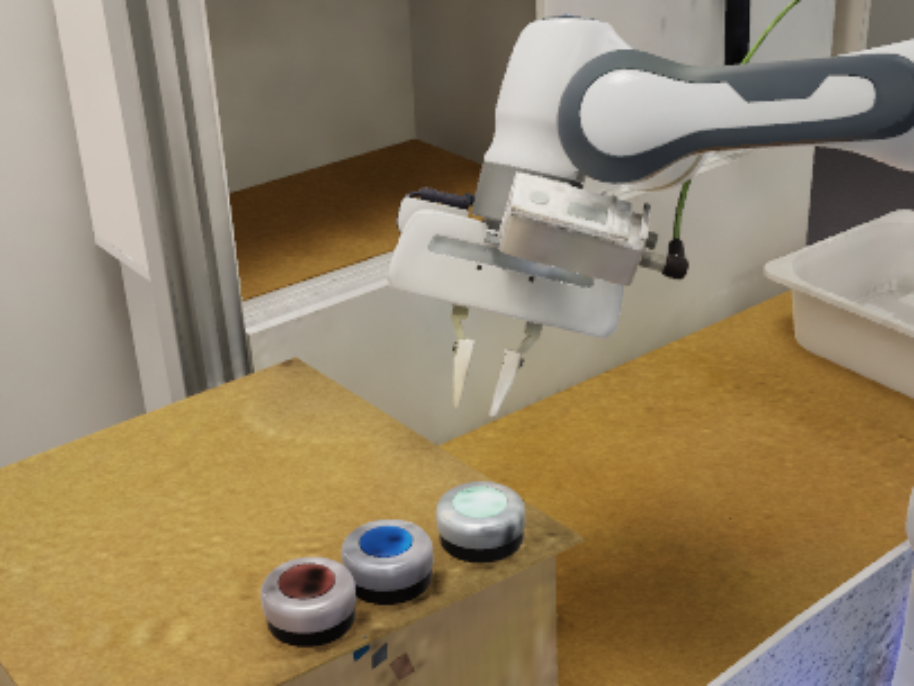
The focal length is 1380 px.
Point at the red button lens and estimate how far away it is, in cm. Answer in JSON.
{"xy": [296, 588], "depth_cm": 104.2}
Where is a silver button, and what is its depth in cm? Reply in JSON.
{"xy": [377, 585], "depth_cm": 106.5}
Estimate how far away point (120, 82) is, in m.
1.28
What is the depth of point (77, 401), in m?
1.83
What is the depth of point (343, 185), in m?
1.79
